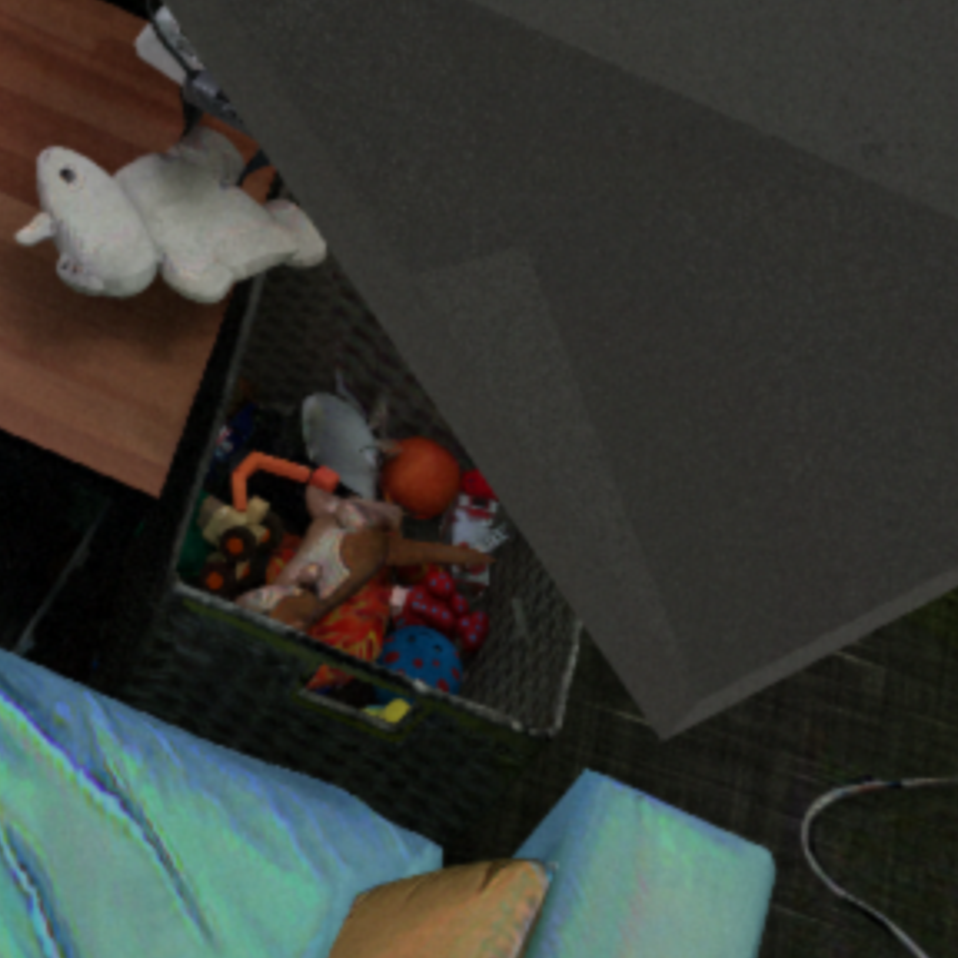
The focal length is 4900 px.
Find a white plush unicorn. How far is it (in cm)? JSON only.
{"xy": [98, 221], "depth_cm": 394.8}
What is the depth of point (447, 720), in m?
4.13
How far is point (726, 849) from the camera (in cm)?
376.6
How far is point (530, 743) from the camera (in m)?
4.14
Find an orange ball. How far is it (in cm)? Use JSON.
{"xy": [417, 483], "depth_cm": 456.9}
